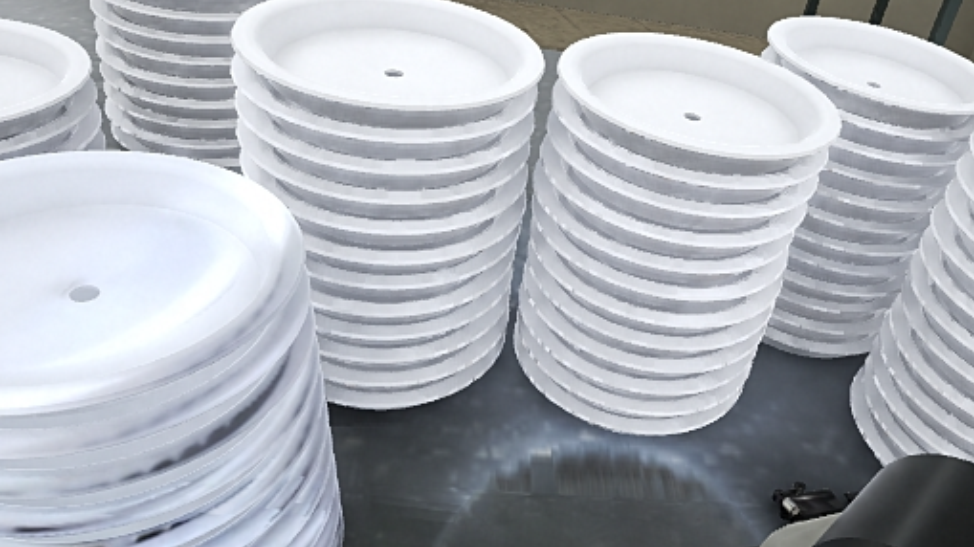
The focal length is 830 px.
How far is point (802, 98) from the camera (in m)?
0.543
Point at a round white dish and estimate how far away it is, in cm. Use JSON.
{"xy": [611, 75], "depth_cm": 56.1}
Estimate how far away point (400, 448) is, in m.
0.543
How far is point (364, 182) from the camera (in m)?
0.464
